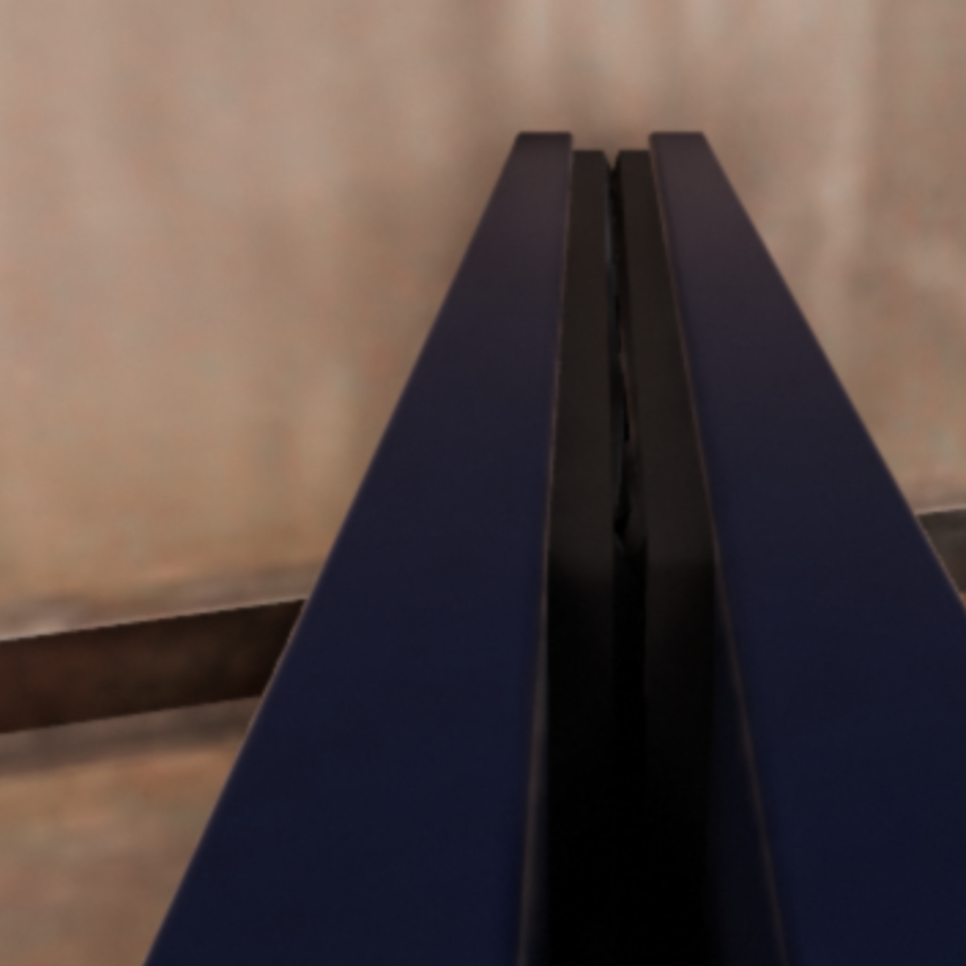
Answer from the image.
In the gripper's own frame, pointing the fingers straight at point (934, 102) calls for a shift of 2.4 cm to the right and 1.3 cm up.
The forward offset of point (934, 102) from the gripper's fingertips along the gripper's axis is 1.1 cm.
